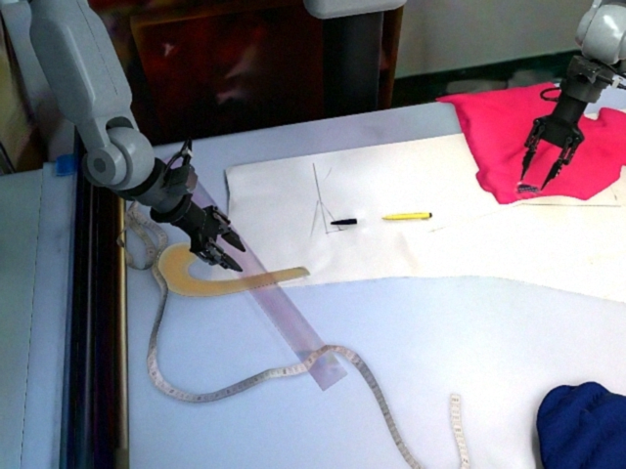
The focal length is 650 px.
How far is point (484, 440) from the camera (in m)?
1.04
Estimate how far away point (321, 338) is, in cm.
115.3
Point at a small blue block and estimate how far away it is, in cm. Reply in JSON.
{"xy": [63, 169], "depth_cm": 139.1}
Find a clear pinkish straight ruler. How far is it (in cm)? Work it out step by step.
Location: (278, 298)
Endpoints: (275, 326), (298, 309)
Apparent size = sqrt((298 - 275)^2 + (326 - 309)^2) = 29 px
Actual size: about 5.2 cm
Distance from the camera = focal length * actual size / apparent size = 650 * 5.2 / 29 = 116.6 cm
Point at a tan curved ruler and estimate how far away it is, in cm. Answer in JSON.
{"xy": [177, 266], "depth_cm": 124.5}
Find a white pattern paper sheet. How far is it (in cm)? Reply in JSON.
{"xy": [304, 188], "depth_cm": 134.5}
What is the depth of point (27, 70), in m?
1.74
